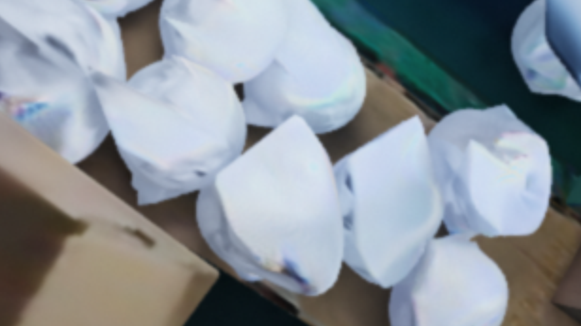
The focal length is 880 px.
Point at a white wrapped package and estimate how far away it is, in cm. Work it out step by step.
Location: (268, 189)
Edge pixels: (237, 158), (334, 282)
Span in the image = sqrt((334 - 237)^2 + (282 - 158)^2) = 157 px
Real span: about 17.8 cm
Depth = focal length * real span / span in the image = 880 * 17.8 / 157 = 99.8 cm
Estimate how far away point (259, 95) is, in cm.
107.3
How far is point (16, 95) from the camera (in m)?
0.896
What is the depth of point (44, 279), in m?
0.755
